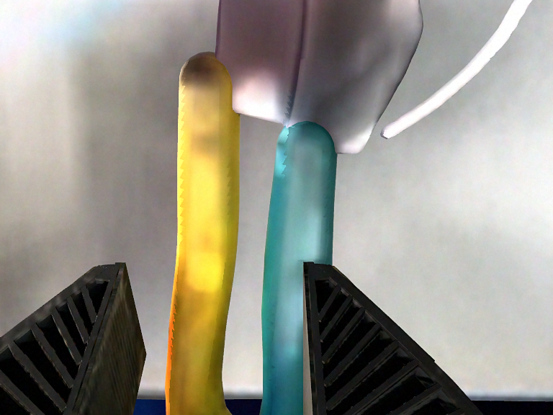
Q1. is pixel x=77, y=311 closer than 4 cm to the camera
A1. no

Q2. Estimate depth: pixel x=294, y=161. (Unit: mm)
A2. 90

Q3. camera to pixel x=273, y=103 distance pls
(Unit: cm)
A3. 9.3

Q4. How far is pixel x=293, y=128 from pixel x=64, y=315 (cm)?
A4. 4.9

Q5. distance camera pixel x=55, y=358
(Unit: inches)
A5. 2.9

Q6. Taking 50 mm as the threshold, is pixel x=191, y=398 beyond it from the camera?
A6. yes

